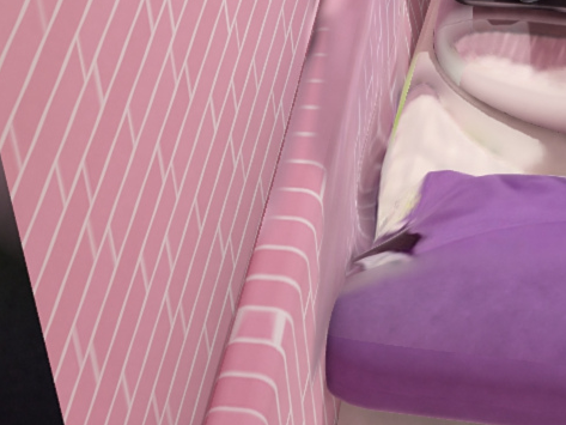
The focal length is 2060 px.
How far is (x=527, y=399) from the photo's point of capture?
2226mm

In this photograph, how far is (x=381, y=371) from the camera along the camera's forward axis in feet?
7.300

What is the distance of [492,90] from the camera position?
8.714 ft

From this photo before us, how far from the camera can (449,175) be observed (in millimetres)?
2504

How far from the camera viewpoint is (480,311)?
7.424ft

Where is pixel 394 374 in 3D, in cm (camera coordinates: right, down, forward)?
(12.0, 17.5, 222.5)

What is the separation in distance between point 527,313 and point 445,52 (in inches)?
20.85

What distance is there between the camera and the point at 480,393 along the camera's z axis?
2226mm

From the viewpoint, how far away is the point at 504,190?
2444 mm

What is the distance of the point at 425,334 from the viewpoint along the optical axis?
2.236 meters

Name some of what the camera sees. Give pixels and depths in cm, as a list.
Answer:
- purple pillow [487, 335]: 223.8 cm

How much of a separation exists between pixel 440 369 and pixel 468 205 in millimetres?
274

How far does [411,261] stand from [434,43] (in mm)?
460

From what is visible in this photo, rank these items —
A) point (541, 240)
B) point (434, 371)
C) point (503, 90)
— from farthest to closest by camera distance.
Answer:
1. point (503, 90)
2. point (541, 240)
3. point (434, 371)

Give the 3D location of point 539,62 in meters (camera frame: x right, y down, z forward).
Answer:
(0.330, -0.193, 2.643)

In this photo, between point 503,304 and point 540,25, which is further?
point 540,25

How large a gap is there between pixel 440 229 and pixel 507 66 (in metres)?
0.342

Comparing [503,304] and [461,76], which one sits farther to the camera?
[461,76]
